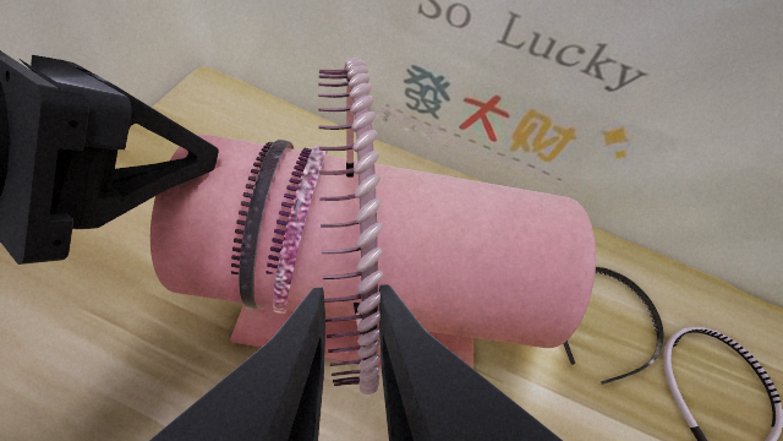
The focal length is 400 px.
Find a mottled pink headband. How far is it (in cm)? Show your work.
Position in the image: (284, 281)
Edge pixels: (272, 300), (311, 149)
Apparent size = sqrt((311 - 272)^2 + (300 - 149)^2) = 156 px
True size: about 10.2 cm
Distance from the camera = focal length * true size / apparent size = 400 * 10.2 / 156 = 26.2 cm
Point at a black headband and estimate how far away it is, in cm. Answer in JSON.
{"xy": [617, 275], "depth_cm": 49.0}
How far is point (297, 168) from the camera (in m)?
0.248
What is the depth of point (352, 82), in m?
0.129
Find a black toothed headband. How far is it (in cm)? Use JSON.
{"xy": [250, 230], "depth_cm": 23.0}
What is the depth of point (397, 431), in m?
0.097
